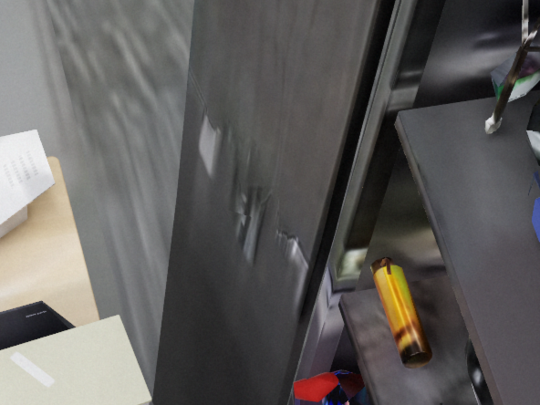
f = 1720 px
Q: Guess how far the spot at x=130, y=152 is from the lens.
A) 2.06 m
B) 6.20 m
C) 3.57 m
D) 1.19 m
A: C
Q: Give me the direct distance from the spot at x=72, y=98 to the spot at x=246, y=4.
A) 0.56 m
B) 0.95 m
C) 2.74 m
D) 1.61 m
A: D
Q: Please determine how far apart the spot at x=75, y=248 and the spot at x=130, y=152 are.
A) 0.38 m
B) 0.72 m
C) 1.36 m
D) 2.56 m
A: C
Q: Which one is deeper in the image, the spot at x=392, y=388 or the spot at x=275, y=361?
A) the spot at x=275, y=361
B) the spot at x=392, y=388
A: A
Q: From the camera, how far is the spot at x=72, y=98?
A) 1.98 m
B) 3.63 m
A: B
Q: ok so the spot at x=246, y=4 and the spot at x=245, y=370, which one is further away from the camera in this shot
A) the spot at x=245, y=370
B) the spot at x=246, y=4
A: A
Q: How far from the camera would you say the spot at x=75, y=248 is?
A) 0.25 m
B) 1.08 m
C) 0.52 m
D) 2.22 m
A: D
